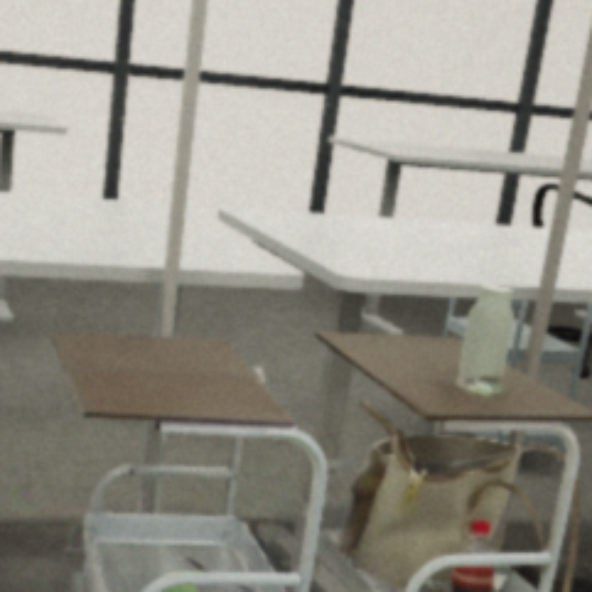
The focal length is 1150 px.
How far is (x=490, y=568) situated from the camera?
172.0cm

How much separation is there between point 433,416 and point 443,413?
2.2cm

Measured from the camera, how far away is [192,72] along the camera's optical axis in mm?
1744

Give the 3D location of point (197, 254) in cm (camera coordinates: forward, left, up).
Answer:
(199.8, 17.1, 7.2)

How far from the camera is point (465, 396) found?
1.680m

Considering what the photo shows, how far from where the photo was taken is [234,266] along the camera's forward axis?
1927 mm

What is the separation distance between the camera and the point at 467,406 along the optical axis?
1634mm

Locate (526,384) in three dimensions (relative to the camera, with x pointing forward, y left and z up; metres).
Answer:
(1.788, -0.349, -0.136)

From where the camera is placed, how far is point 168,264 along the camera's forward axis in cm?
180.0

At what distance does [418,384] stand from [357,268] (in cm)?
39.0

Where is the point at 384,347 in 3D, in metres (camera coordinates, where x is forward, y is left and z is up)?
(1.892, -0.142, -0.085)

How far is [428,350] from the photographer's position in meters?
1.917

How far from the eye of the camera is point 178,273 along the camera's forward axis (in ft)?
5.935

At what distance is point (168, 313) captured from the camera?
5.965 feet
